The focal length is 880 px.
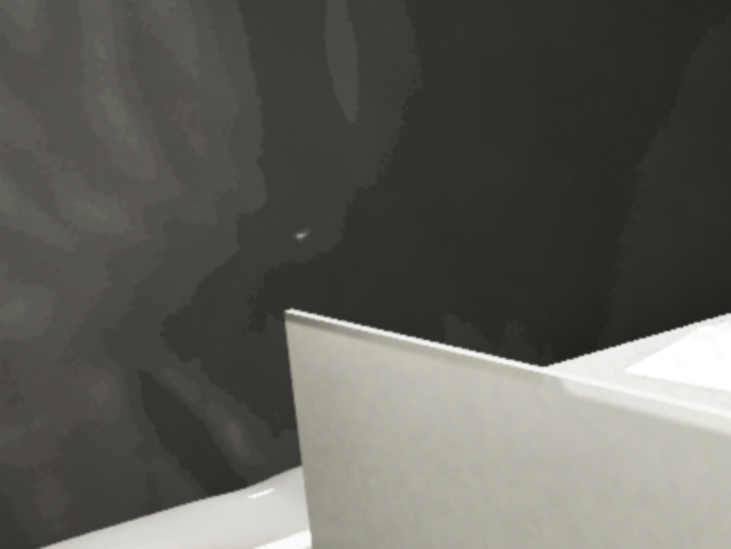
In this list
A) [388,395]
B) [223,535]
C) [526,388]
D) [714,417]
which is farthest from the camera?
[223,535]

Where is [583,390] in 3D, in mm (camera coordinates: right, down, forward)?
(169, 91, 699)

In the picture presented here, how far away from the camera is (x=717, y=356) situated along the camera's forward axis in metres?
2.020

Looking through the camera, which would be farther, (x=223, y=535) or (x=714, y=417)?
(x=223, y=535)

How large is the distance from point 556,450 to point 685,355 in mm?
1456

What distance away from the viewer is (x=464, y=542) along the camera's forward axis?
0.843m

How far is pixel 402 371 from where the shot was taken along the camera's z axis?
0.856 m

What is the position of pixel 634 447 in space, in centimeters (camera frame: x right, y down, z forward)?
(20.1, 13.0, 67.5)

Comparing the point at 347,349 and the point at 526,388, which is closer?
the point at 526,388

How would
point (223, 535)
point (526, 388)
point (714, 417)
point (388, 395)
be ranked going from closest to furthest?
point (714, 417) < point (526, 388) < point (388, 395) < point (223, 535)

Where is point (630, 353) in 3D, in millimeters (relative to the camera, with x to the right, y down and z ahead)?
(626, 188, 2133)

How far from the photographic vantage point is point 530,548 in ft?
2.559

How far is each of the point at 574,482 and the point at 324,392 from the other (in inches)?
12.64

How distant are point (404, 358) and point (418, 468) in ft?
0.371

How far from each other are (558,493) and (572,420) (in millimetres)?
71

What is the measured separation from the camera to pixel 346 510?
38.67 inches

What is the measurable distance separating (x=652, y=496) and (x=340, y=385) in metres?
0.360

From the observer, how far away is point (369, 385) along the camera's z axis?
901 mm

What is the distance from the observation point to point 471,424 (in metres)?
0.800

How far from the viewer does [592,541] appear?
72.6 cm

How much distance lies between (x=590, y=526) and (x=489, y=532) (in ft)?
0.386

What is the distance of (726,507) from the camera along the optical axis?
0.629 metres
